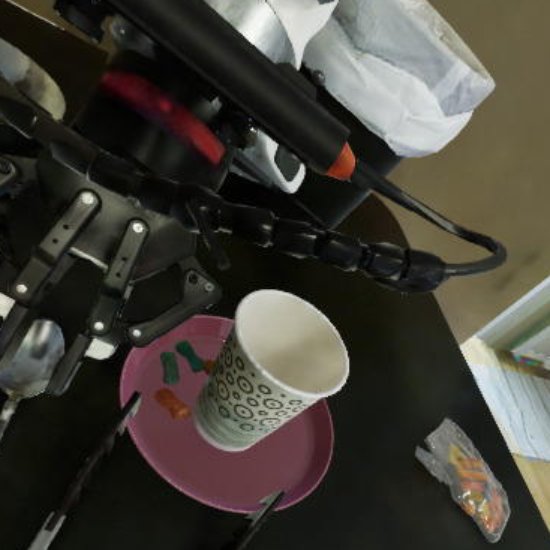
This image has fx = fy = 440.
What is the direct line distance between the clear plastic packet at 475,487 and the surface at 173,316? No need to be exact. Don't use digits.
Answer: Thirty-nine centimetres.
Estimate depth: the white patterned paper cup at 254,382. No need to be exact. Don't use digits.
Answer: Twenty-eight centimetres.
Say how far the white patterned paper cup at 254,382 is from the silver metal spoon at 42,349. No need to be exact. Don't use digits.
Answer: Sixteen centimetres.
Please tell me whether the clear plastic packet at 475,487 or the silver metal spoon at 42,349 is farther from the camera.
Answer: The clear plastic packet.
